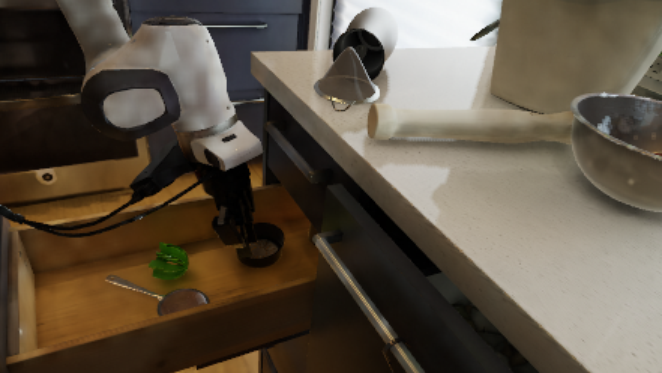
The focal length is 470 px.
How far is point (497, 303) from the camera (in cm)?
37.7
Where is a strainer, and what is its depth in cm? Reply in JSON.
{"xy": [168, 304], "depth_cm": 70.3}
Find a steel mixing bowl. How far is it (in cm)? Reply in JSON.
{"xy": [634, 131], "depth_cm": 58.0}
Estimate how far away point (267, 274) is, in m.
0.801
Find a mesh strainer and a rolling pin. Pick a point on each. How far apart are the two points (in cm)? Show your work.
Mesh strainer: pixel (346, 74), depth ≈ 63.3 cm
Rolling pin: pixel (446, 122), depth ≈ 55.7 cm
Difference across the image ≈ 14.6 cm
Depth difference = 63.3 − 55.7 = 7.6 cm
Distance = √(difference across the image² + depth difference²) = √(14.6² + 7.6²) = 16.5 cm
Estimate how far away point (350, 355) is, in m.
0.577
